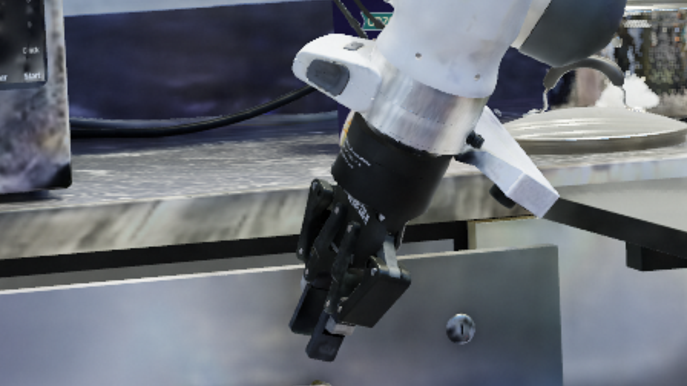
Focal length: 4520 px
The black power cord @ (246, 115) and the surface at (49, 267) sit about 1.8 ft from each other.
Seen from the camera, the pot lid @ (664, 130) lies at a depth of 11.7 ft.
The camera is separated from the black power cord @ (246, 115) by 12.8 ft.
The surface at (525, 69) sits 13.4 ft from the camera.
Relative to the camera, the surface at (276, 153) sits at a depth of 12.1 ft.
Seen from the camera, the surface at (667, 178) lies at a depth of 11.1 ft.
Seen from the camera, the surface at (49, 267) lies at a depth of 11.1 ft.
